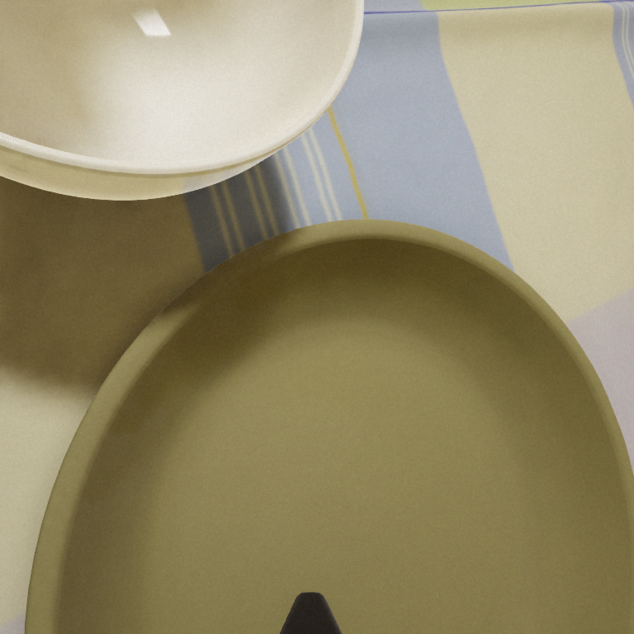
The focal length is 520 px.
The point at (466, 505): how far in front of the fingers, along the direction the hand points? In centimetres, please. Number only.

10.0

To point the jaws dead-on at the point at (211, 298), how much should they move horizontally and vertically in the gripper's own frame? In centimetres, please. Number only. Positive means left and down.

[+2.6, -4.9]

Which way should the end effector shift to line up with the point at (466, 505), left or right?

right

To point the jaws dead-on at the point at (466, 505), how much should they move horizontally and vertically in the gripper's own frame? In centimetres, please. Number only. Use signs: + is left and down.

[-6.4, +4.4]

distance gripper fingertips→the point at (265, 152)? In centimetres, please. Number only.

9.2

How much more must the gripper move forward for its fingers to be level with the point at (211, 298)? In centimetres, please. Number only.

5.9

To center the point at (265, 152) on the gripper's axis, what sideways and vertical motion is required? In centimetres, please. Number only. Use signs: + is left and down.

[+0.9, -8.6]

